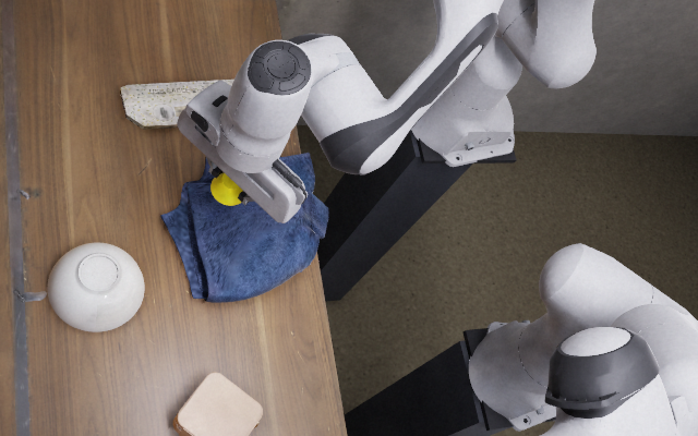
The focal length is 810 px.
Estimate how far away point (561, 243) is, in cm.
266.8
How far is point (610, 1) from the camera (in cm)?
218.5
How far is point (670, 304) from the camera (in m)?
1.066
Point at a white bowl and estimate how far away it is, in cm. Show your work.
Location: (96, 276)
Endpoints: (47, 287), (143, 287)
Span in pixels = 143 - 47 = 96 px
Actual span ~ 13.7 cm
Depth = focal length * actual span / span in pixels = 810 * 13.7 / 96 = 115.6 cm
